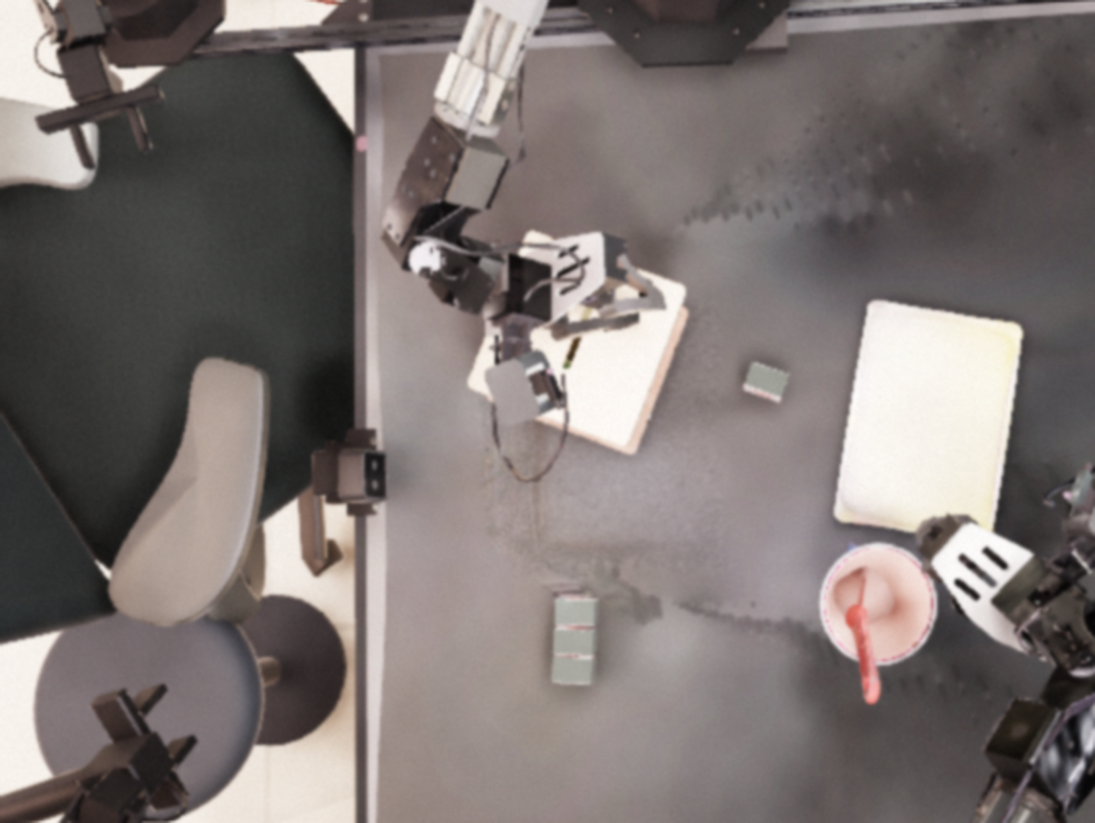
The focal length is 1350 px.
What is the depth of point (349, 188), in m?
1.534
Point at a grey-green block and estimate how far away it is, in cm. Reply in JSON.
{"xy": [573, 636], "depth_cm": 119.5}
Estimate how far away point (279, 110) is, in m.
1.553
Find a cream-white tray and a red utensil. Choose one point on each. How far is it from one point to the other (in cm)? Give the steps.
Cream-white tray: at (926, 408), depth ≈ 123.1 cm
Red utensil: at (854, 621), depth ≈ 112.5 cm
Gap in the image plane ≈ 19.3 cm
Depth gap = 123.1 − 112.5 = 10.6 cm
Total distance = √(gap in the image plane² + depth gap²) = √(19.3² + 10.6²) = 22.0 cm
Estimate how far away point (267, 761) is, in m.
1.993
